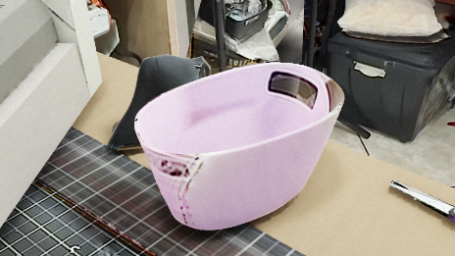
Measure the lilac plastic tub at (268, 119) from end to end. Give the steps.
Actual size ≈ 13.6 cm
Edge pixels: (154, 177), (344, 101)
Size in the image = √((344 − 154)² + (177 − 101)²) = 205 px
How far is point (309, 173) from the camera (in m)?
0.393
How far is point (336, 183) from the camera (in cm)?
42.5
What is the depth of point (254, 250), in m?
0.367
